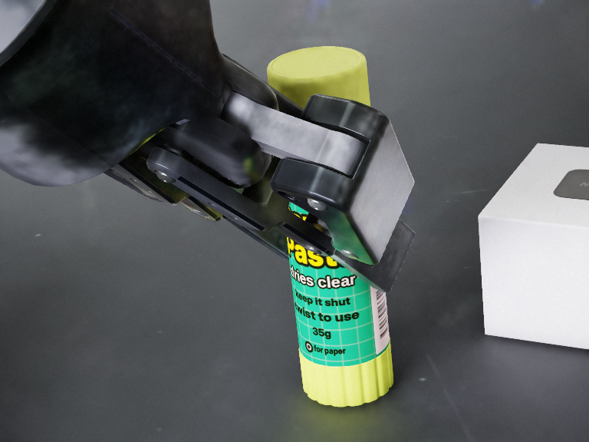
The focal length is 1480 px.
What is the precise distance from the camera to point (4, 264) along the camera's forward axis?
0.603 meters

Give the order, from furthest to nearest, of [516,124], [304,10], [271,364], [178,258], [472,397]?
[304,10] > [516,124] > [178,258] > [271,364] > [472,397]

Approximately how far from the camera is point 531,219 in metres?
0.484

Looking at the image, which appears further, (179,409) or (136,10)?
(179,409)

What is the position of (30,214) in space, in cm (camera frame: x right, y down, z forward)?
(-11.6, -0.3, 64.6)

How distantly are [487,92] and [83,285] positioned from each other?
24.4 cm

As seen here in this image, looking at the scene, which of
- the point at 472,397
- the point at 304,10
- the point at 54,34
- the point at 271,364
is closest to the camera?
the point at 54,34

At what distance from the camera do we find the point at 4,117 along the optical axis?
13.23 inches

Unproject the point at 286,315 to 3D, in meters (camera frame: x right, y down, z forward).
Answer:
(-0.003, 0.034, 0.539)

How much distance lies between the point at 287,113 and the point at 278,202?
0.98 inches

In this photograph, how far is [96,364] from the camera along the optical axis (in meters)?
0.520

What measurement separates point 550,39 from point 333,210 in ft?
1.471

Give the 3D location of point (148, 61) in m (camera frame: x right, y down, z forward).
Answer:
(-0.034, -0.037, 0.343)

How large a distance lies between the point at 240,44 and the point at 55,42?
1.674 feet

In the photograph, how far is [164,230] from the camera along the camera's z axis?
616 mm

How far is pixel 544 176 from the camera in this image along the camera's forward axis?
514 millimetres

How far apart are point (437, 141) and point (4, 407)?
257 mm

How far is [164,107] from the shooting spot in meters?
0.352

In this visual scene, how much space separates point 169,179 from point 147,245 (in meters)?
0.220

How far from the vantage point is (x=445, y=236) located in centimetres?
58.3

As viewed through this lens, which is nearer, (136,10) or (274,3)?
(136,10)

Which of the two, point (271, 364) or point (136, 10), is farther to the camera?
point (271, 364)

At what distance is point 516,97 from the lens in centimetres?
71.1
